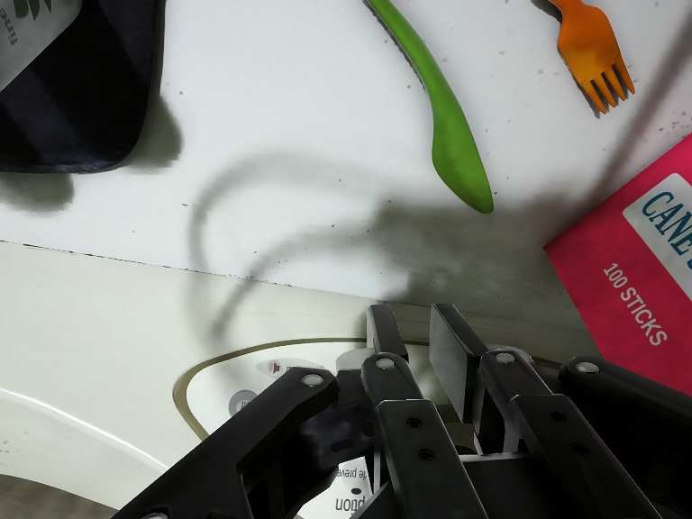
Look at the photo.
At what distance from the camera does the green utensil seen at (461, 166) appear?
[A] 282 mm [B] 463 mm
Answer:
[A] 282 mm
Is it an upward or downward move in the gripper's image to point at the green utensil seen at (461, 166)?
[A] down [B] up
Answer:
[B] up
Should the hand be moved left or right to match up with the green utensil seen at (461, 166)?
[A] left [B] right
Answer:
[B] right
